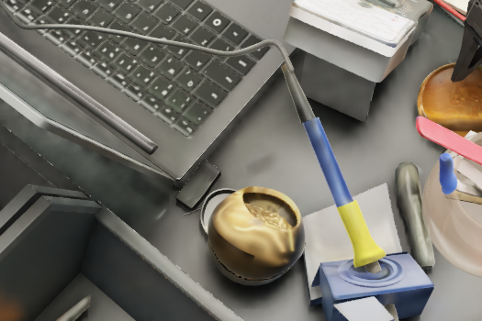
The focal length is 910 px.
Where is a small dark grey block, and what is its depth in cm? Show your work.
Location: (203, 182)
Endpoints: (183, 206), (213, 165)
Apparent size = sqrt((213 - 183)^2 + (206 - 165)^2) = 51 px
Real size ≈ 3.9 cm
Depth = focal length * real size / apparent size = 910 * 3.9 / 51 = 69.6 cm
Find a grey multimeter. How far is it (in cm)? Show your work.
Location: (373, 19)
Endpoints: (296, 0), (397, 65)
Apparent size = sqrt((397 - 296)^2 + (65 - 0)^2) = 120 px
Real size ≈ 8.8 cm
Depth = focal length * real size / apparent size = 910 * 8.8 / 120 = 66.7 cm
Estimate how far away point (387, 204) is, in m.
0.681
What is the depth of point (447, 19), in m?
0.774
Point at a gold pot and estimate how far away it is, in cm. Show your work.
Location: (248, 239)
Endpoints: (211, 257), (300, 213)
Apparent size = sqrt((300 - 211)^2 + (257 - 213)^2) = 99 px
Real size ≈ 7.1 cm
Depth = focal length * real size / apparent size = 910 * 7.1 / 99 = 65.3 cm
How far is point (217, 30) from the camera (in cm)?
75.2
